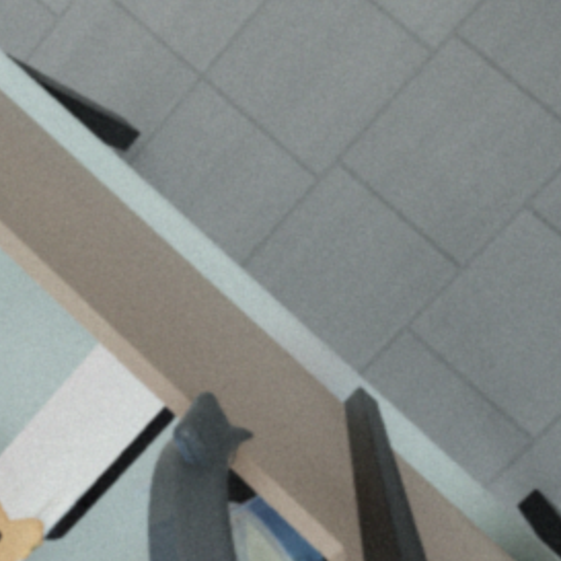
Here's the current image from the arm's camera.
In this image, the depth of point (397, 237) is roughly 135.6 centimeters.
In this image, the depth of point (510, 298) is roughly 135.5 centimeters.
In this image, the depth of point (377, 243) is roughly 135.9 centimeters.
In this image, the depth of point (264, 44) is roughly 134.0 centimeters.
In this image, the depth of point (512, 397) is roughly 136.8 centimeters.
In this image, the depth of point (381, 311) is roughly 136.8 centimeters.
